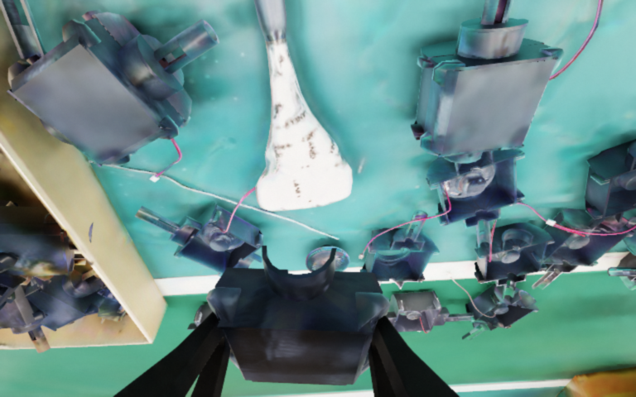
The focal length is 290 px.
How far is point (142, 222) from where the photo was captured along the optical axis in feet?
0.95

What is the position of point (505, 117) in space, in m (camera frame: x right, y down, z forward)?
(0.111, -0.048, 0.171)

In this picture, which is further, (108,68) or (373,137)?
(373,137)

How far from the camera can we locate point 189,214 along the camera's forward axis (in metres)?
0.28

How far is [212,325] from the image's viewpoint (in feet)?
0.34

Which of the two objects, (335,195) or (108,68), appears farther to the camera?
(335,195)

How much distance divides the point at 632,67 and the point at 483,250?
184 millimetres

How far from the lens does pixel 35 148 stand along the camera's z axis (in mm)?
192

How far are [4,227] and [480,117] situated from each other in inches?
12.76

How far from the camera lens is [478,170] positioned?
9.65 inches

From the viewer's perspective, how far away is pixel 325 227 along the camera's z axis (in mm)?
305

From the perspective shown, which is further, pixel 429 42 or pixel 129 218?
pixel 129 218

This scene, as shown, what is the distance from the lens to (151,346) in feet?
1.55

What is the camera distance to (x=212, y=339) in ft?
0.34

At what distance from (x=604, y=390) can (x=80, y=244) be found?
0.95 metres

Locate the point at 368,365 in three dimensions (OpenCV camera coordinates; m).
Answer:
(0.024, 0.080, 0.137)

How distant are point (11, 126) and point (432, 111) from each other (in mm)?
260
